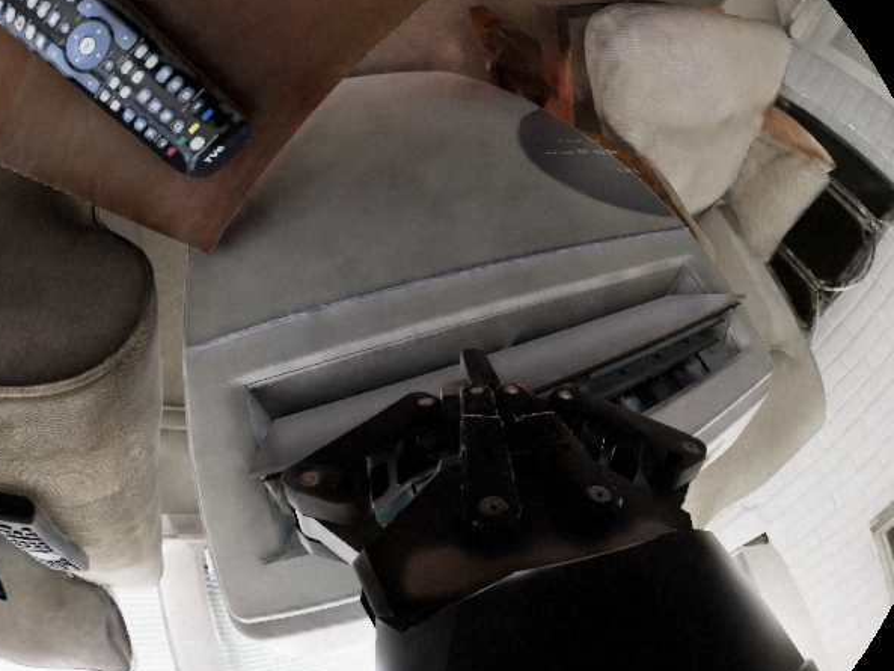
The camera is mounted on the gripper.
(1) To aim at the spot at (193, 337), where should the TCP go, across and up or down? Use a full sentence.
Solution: The horizontal and vertical correction to target the spot at (193, 337) is 163 mm left and 2 mm up.
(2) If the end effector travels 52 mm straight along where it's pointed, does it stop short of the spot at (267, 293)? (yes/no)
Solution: yes
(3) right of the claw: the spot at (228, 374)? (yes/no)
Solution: no
